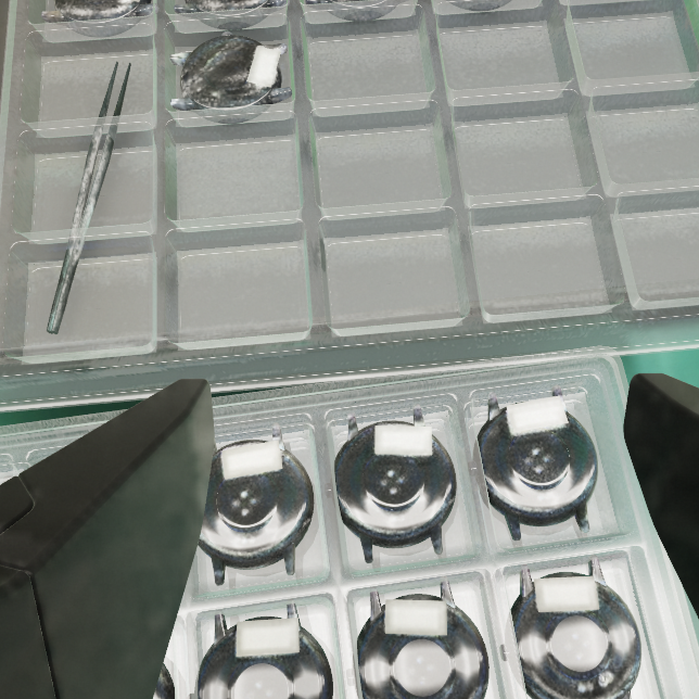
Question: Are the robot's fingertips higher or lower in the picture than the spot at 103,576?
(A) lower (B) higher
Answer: B

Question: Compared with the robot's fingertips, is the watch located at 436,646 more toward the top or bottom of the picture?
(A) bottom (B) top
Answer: A

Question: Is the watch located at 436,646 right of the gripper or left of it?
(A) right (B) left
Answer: A

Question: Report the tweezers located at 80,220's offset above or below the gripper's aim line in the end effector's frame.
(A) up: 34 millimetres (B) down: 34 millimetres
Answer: B

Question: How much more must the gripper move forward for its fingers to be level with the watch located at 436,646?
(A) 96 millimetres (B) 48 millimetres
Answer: A

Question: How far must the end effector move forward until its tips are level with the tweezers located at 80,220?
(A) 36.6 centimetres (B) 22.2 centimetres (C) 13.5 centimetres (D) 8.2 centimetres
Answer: B

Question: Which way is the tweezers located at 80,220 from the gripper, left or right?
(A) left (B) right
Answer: A

